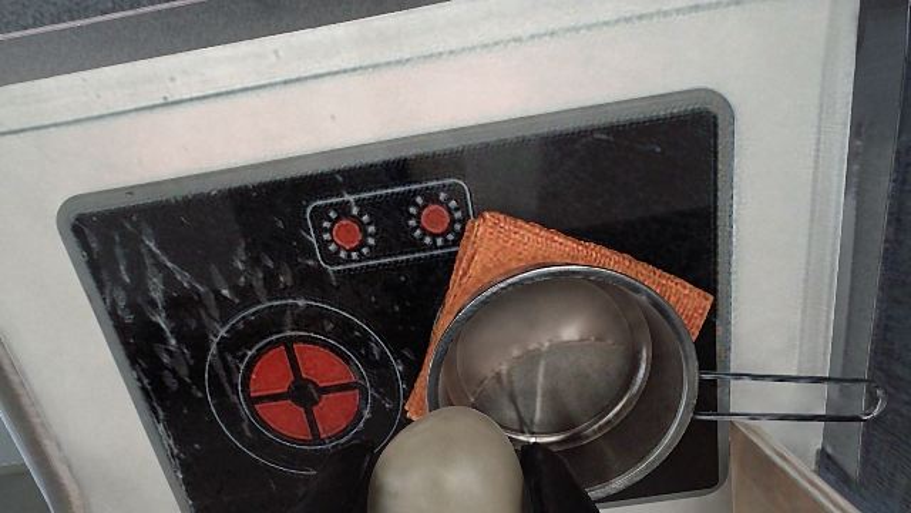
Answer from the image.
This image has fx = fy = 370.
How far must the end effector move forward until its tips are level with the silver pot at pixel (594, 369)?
59 millimetres
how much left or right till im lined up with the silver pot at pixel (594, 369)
Right 64 millimetres
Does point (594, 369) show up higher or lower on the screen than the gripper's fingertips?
Higher
